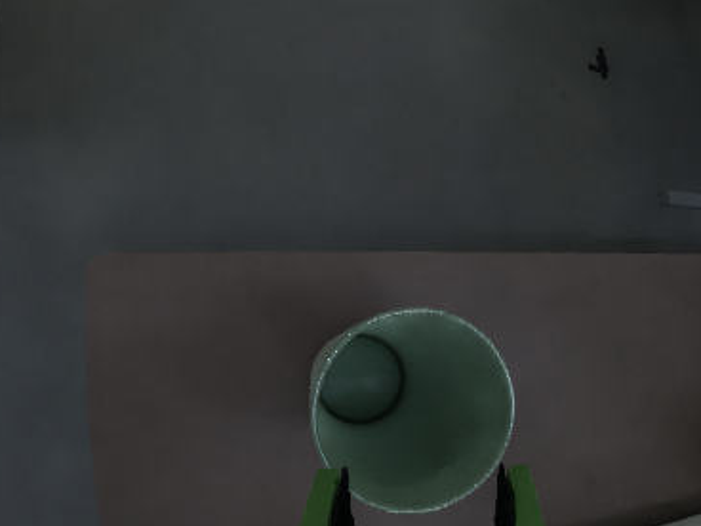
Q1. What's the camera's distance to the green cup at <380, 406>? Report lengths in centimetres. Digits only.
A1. 38

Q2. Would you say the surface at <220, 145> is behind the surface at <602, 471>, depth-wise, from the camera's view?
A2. yes

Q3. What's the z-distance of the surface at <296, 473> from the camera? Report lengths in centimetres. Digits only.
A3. 37

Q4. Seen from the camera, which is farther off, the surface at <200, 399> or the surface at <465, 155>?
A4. surface at <465, 155>

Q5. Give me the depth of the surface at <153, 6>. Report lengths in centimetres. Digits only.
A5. 131

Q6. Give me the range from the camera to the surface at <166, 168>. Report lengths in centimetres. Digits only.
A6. 127

